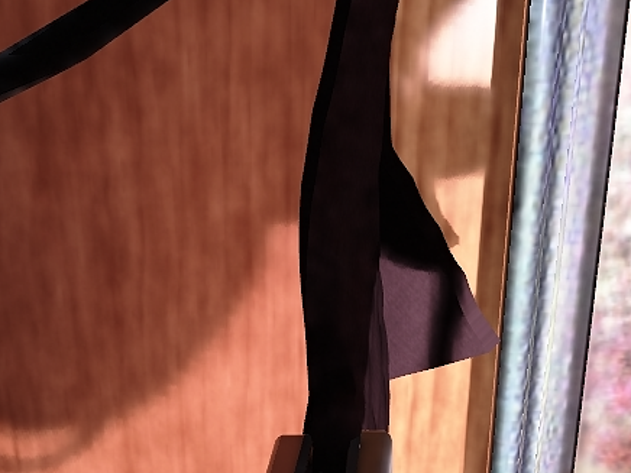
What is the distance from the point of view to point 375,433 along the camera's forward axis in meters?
0.158

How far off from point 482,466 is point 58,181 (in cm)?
20.6

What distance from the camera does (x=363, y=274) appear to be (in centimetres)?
19.0

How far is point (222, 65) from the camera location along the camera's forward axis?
0.336 meters

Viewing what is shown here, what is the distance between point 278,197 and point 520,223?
0.336ft

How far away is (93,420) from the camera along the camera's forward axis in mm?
395

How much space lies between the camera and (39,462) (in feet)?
1.327

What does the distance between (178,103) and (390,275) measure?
11.4cm

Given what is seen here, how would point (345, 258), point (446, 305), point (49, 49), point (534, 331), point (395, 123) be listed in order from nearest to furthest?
point (49, 49), point (345, 258), point (446, 305), point (534, 331), point (395, 123)

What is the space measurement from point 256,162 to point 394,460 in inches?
5.51

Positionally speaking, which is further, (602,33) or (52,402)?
(52,402)

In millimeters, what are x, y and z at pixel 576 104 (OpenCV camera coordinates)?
(81, -41, 282)

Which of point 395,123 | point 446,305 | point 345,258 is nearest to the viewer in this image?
point 345,258

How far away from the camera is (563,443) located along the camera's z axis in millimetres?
329

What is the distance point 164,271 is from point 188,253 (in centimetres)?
1.3

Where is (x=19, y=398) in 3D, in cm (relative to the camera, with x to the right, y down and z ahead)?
(-12.2, 6.7, 39.4)

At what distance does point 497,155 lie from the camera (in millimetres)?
338

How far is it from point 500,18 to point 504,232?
80 mm

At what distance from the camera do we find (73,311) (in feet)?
1.238

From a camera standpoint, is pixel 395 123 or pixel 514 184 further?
pixel 395 123

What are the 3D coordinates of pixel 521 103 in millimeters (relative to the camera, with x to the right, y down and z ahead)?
(62, -40, 275)

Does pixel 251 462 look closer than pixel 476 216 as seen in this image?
No

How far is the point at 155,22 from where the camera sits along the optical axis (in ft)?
1.094
